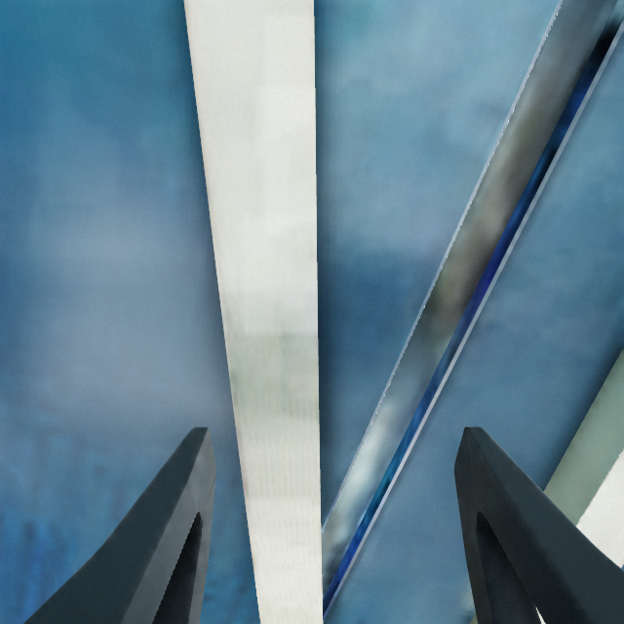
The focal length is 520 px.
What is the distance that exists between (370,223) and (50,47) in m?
0.071

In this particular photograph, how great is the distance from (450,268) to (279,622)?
0.111 metres

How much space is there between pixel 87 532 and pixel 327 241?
0.113 meters

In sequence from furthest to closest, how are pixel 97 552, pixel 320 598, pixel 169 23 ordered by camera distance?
1. pixel 320 598
2. pixel 169 23
3. pixel 97 552

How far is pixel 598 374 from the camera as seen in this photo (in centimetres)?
13.2

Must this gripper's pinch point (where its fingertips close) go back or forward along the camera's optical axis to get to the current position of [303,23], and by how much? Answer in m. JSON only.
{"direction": "back", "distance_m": 0.021}

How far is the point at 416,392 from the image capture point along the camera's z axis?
0.140 metres

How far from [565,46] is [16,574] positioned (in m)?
0.203

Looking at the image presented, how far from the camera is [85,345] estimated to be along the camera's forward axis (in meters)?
0.127

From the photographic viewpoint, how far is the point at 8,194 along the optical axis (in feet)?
0.362

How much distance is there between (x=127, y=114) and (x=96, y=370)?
0.062 meters

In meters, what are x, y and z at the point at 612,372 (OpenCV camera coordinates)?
(0.075, 0.015, 0.130)

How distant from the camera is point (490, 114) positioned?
4.12 inches

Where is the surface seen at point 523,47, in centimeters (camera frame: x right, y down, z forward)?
(4.0, -5.0, 9.9)

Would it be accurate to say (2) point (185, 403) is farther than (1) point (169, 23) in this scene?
Yes

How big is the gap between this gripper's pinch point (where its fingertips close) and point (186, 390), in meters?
0.046

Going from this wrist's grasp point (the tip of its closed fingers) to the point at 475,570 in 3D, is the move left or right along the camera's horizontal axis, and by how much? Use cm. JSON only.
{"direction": "right", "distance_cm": 2.5}

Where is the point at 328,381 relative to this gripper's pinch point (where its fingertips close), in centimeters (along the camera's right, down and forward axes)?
(-0.1, -0.9, 2.7)

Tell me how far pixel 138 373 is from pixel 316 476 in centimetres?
5.0

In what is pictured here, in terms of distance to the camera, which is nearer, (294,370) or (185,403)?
(294,370)

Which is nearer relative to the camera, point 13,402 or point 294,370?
point 294,370

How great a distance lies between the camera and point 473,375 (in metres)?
0.132

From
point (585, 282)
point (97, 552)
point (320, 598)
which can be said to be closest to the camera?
point (97, 552)

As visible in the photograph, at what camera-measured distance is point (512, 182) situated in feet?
0.381

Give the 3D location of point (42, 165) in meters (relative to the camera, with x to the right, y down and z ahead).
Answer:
(-0.055, -0.030, 0.108)

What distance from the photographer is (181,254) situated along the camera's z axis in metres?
0.117

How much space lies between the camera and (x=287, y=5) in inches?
3.27
